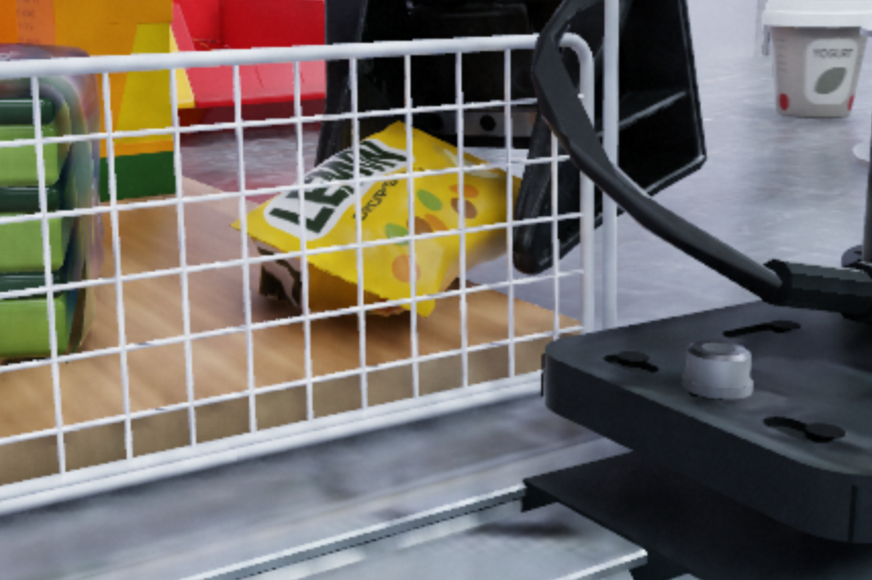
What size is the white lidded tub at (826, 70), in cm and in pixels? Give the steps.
Actual size ≈ 5.8 cm
Edges: (816, 118), (818, 27)
Size in pixels = √((818 - 816)² + (118 - 27)²) = 91 px
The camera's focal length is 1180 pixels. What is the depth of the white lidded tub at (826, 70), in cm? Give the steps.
Distance = focal length · actual size / size in pixels = 1180 · 5.8 / 91 = 75.2 cm
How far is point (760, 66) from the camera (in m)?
1.16
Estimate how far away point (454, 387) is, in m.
0.26
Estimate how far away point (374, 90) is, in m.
0.36
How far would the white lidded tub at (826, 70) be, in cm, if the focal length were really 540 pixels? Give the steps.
Distance = focal length · actual size / size in pixels = 540 · 5.8 / 91 = 34.4 cm
